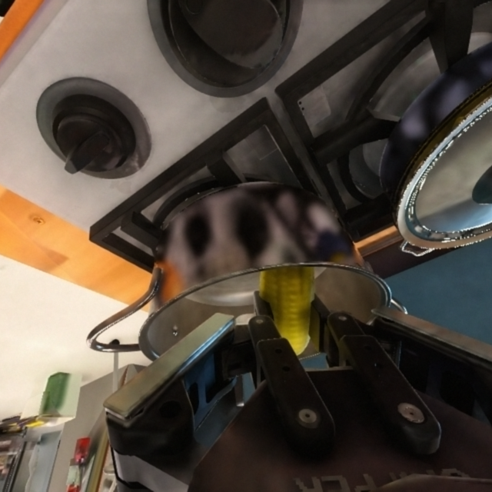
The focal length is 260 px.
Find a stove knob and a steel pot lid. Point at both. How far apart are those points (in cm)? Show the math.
Stove knob: at (91, 136), depth: about 11.3 cm
Steel pot lid: at (450, 202), depth: about 12.3 cm
Offset in the image plane: about 16.5 cm
Depth offset = 12.3 - 11.3 = 1.0 cm
Distance = sqrt(offset in the image plane^2 + depth offset^2) = sqrt(16.5^2 + 1.0^2) = 16.5 cm
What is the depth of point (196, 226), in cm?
12.0
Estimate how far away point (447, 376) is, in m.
0.10
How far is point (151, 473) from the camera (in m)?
0.07
